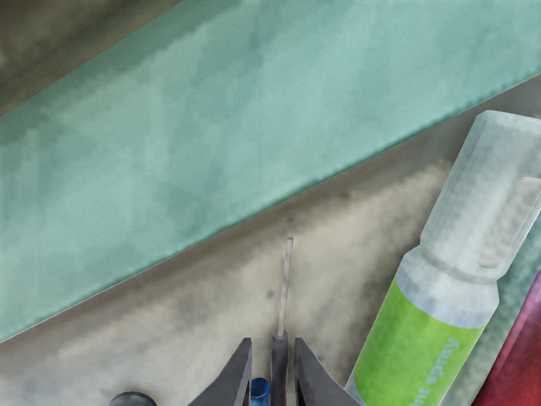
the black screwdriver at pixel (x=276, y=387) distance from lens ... 133 millimetres
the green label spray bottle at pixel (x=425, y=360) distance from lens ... 99 millimetres
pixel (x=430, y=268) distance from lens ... 99 millimetres
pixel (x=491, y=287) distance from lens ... 95 millimetres
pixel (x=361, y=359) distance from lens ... 120 millimetres
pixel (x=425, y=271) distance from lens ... 99 millimetres
